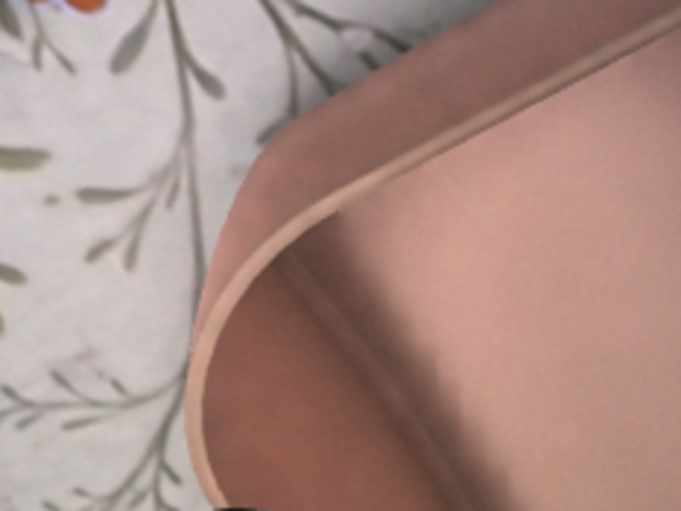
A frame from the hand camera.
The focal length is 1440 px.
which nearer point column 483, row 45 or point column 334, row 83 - Point column 483, row 45.
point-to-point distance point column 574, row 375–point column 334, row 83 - 5.9 cm.
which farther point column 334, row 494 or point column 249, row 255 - Point column 334, row 494.
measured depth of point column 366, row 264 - 20.1 cm.
